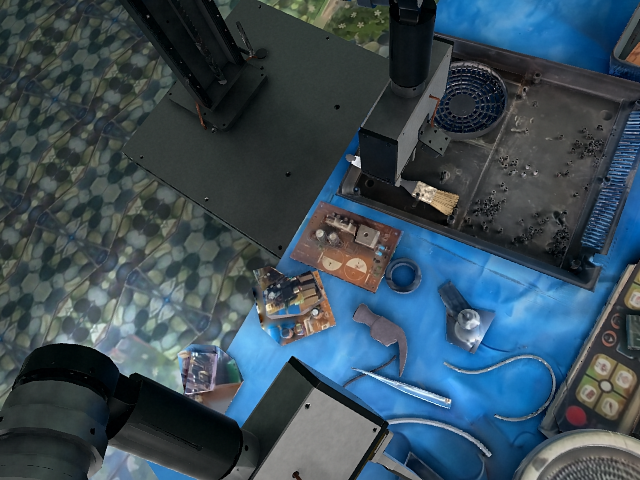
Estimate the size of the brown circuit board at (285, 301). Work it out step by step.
Physical span ~ 10.5 cm
Endpoints: (257, 311), (323, 289)
Span in the image = sqrt((323 - 257)**2 + (311 - 289)**2) = 70 px
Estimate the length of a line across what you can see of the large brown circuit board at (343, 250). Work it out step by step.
Physical span ~ 10.0 cm
Endpoints: (333, 275), (359, 215)
Span in the image = sqrt((359 - 333)**2 + (275 - 215)**2) = 65 px
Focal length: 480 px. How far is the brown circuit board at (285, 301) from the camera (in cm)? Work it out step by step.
Depth = focal length * physical span / span in the image = 480 * 10.5 / 70 = 72.0 cm
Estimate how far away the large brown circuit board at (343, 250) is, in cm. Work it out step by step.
Depth = focal length * physical span / span in the image = 480 * 10.0 / 65 = 73.8 cm
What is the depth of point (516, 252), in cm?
64.5
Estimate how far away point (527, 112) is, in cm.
71.1
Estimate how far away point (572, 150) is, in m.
0.67
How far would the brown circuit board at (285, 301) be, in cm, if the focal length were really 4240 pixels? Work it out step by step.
Depth = focal length * physical span / span in the image = 4240 * 10.5 / 70 = 636.0 cm
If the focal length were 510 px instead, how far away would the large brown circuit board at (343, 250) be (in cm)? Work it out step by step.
Depth = focal length * physical span / span in the image = 510 * 10.0 / 65 = 78.5 cm
